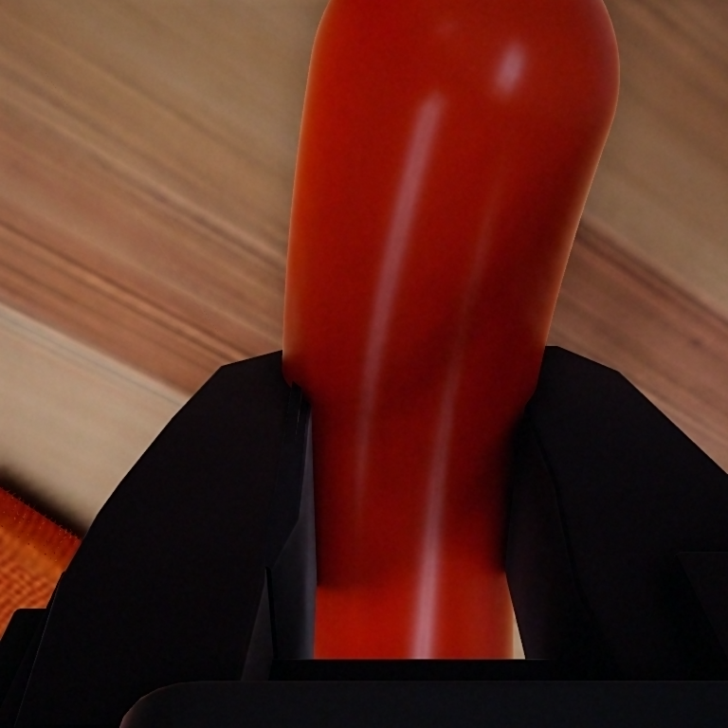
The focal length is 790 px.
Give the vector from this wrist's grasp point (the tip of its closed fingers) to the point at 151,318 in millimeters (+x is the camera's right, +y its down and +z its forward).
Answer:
(-39, -14, 33)

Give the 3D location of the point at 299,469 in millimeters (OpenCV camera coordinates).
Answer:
(-5, 9, 65)

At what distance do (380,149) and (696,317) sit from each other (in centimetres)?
8.5

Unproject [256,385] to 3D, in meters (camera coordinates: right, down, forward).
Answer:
(-0.011, 0.002, 0.078)

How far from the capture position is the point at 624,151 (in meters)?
0.113

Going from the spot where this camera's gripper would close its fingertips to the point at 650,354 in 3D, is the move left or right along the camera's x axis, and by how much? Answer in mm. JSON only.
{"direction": "right", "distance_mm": 42}

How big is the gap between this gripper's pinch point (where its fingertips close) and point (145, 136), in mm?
56

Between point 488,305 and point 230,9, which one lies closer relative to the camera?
point 488,305

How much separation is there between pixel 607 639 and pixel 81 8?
9.8 centimetres

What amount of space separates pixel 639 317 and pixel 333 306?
75mm

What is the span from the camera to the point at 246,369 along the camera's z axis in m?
0.082

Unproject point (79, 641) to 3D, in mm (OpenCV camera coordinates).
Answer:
(-18, 17, 49)

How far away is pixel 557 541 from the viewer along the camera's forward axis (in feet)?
0.207

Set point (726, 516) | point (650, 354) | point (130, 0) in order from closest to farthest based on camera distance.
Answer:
point (726, 516) → point (130, 0) → point (650, 354)

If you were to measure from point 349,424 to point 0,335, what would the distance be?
0.266 feet

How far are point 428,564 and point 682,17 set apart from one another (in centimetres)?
7.8

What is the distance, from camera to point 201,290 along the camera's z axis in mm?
125

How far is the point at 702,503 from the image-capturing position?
0.207 ft

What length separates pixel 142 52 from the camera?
0.349ft

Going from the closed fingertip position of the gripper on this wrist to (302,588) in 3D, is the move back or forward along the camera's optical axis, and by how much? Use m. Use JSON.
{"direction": "back", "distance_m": 0.030}

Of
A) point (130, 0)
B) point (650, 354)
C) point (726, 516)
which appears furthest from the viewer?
point (650, 354)

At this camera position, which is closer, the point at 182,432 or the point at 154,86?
the point at 182,432

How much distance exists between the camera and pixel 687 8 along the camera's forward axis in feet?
0.340

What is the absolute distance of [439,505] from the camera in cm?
7.6

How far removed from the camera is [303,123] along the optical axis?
0.223ft

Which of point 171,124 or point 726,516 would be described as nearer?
point 726,516

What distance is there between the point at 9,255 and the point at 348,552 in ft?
0.249
